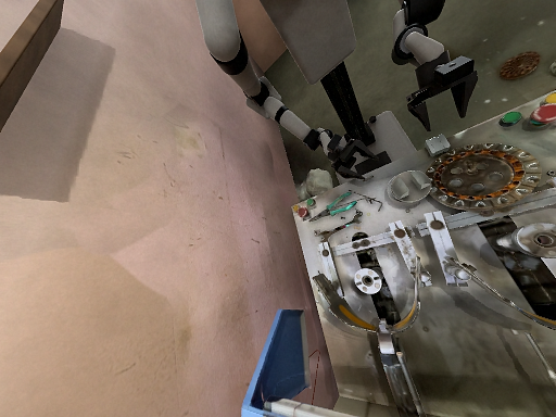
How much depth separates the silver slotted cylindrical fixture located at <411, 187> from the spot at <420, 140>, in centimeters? 73.1 centimetres
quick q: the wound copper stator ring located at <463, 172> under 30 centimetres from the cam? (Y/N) N
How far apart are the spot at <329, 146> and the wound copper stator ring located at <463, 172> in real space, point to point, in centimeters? 31.5 centimetres
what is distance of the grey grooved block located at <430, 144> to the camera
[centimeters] 44.5 centimetres
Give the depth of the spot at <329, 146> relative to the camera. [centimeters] 47.6 centimetres
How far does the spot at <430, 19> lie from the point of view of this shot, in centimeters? 34.8 centimetres
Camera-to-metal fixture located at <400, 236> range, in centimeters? 41.7 centimetres
